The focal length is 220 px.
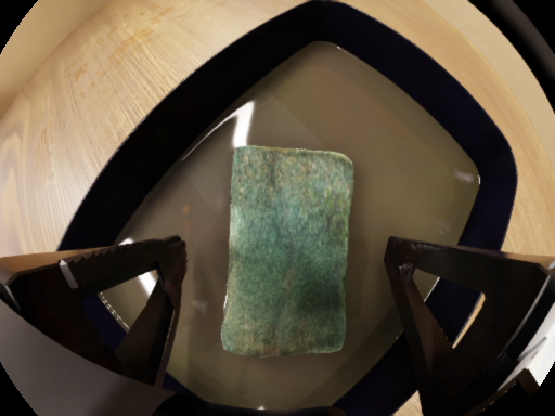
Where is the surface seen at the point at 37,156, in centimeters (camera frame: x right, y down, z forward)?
(-25.8, -5.5, 12.7)

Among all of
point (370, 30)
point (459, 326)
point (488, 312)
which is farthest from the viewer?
point (370, 30)

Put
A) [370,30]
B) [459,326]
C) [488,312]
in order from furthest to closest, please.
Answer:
[370,30]
[459,326]
[488,312]

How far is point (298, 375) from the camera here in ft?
0.32

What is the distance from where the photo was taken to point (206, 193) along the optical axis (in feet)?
0.37

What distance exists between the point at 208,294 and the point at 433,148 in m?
0.17

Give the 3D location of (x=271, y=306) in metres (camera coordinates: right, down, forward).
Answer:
(-0.003, 0.042, 0.086)

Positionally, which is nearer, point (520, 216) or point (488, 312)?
point (488, 312)

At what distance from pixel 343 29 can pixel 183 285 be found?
0.20m

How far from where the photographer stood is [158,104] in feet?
0.27

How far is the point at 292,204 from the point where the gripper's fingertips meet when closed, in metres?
0.02

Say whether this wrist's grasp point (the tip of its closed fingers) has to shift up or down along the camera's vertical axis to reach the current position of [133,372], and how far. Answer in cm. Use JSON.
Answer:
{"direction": "down", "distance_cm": 3.6}

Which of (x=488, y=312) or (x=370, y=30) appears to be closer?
(x=488, y=312)

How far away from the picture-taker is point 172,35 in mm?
145

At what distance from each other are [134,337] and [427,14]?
0.42 m

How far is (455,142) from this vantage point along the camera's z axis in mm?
120

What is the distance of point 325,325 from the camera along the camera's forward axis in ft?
0.28

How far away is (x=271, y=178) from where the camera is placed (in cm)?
9.5

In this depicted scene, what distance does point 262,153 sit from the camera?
3.74 inches

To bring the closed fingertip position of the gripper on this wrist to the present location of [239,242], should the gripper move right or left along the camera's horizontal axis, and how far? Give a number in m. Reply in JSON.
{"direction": "left", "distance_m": 0.021}

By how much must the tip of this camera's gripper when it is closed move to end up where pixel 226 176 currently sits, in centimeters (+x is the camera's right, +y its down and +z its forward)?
(-3.3, -3.6, 2.1)

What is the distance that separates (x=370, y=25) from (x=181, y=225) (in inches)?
6.92

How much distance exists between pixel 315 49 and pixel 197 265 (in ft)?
0.54

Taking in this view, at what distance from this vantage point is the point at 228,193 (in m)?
0.11

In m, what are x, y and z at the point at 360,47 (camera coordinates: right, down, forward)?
(0.060, -0.116, 0.120)

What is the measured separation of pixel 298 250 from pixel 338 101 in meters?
0.10
